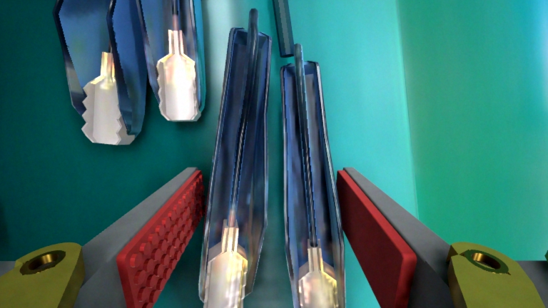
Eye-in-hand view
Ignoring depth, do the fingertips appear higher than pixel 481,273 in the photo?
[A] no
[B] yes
[B] yes
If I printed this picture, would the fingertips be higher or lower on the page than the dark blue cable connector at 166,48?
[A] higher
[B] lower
[B] lower
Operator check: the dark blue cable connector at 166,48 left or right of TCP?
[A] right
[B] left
[B] left
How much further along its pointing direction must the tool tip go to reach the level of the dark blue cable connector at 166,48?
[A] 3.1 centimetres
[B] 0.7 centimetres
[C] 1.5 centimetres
[A] 3.1 centimetres
